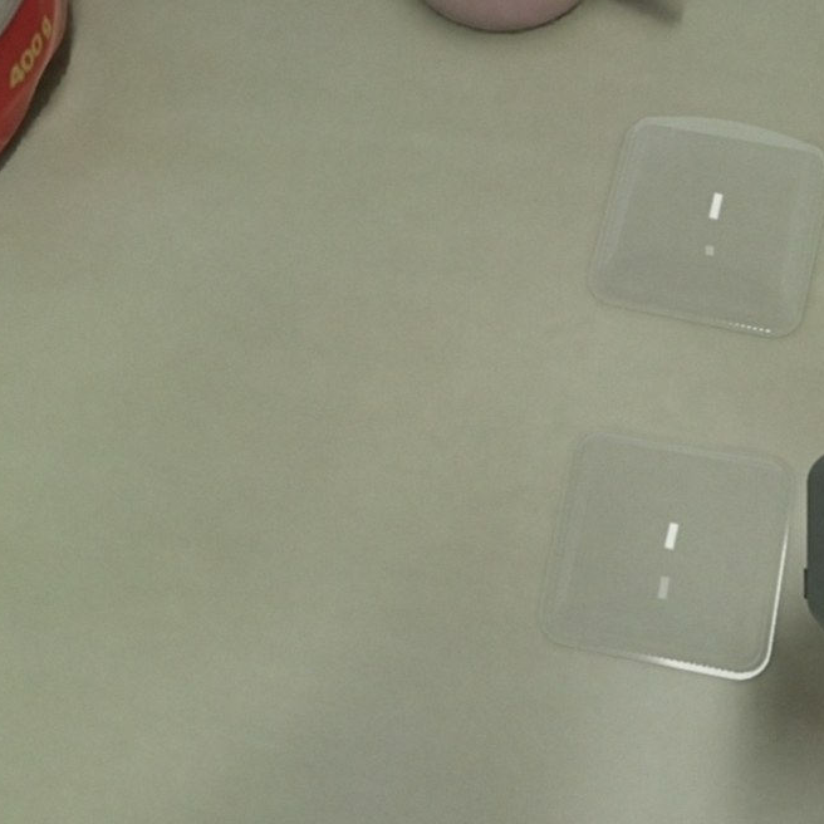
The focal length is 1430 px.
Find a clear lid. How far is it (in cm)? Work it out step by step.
Position in the image: (652, 583)
Edge pixels: (554, 533), (782, 572)
Apparent size = √((782 - 554)² + (572 - 533)²) = 231 px
True size ≈ 7.3 cm
Distance = focal length × true size / apparent size = 1430 × 7.3 / 231 = 45.2 cm
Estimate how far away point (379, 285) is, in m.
0.499
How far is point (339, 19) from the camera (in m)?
0.536
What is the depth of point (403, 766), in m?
0.445
